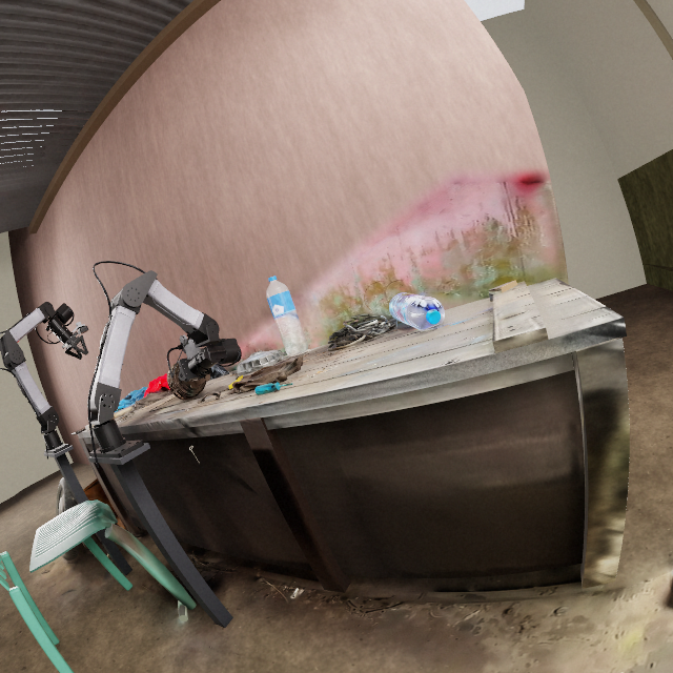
<question>The brown rag at column 274, row 372 is less than 200 centimetres from camera, true? Return a boolean.</question>
<answer>True</answer>
<question>the green seat at column 73, row 527 further from lens than the clear water bottle at column 278, row 302
Return a boolean.</question>
<answer>False</answer>
<question>Judge whether the black cable coil at column 390, row 324 lies more than 200 centimetres away from the camera. Return a boolean.</question>
<answer>False</answer>
<question>How far is the surface at column 133, row 294 from me, looking through this camera in centimetres? A rough figure will do. Write numbers in words.</question>
<answer>Seventy-four centimetres.</answer>
